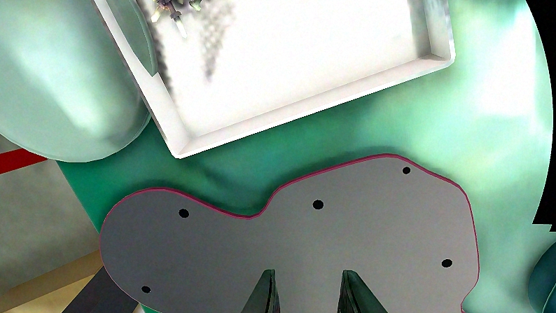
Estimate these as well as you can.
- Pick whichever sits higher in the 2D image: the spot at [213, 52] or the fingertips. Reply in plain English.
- The spot at [213, 52] is higher in the 2D image.
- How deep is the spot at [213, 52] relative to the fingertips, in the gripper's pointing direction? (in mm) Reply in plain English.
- Roughly 75 mm ahead of the tips.
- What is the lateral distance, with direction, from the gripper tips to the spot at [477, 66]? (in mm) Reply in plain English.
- 70 mm right, more or less.
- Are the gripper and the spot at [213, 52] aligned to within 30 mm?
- No
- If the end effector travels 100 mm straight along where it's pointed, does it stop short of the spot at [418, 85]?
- No
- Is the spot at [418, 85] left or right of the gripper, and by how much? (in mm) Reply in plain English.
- Something like 48 mm right.
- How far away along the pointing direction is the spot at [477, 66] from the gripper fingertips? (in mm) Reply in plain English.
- Estimated 68 mm.
